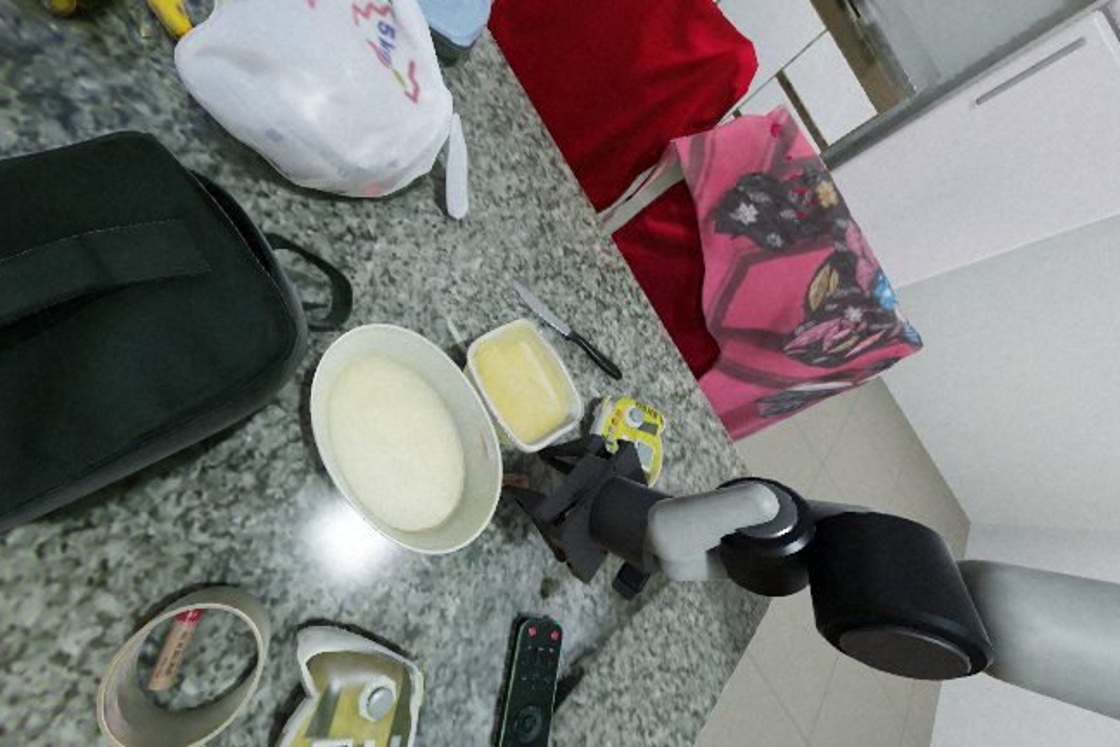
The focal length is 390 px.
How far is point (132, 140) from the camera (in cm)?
23.4
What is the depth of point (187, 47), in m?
0.28
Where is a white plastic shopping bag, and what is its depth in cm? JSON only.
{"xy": [377, 70], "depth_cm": 35.1}
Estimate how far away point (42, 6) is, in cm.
34.3
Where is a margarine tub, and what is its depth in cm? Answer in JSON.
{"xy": [548, 403], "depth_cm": 40.4}
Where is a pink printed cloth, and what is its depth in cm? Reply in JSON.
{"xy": [840, 313], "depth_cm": 54.1}
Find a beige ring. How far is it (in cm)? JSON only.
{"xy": [118, 723], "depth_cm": 23.6}
